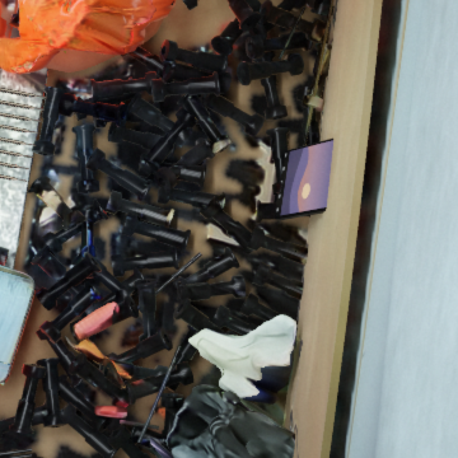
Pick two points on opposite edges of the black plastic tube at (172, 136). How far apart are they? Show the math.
True size ≈ 7.2 cm
Edges: (151, 167), (190, 113)
Size in the image = √((190 - 151)² + (167 - 113)²) = 67 px
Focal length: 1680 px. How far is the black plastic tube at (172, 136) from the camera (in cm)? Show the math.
Depth = focal length · true size / size in the image = 1680 · 7.2 / 67 = 180.5 cm
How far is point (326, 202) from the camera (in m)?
1.717
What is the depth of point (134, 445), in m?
1.769
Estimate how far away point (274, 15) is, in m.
1.810
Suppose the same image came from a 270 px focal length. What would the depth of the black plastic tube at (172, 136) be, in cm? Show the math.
Depth = focal length · true size / size in the image = 270 · 7.2 / 67 = 29.0 cm
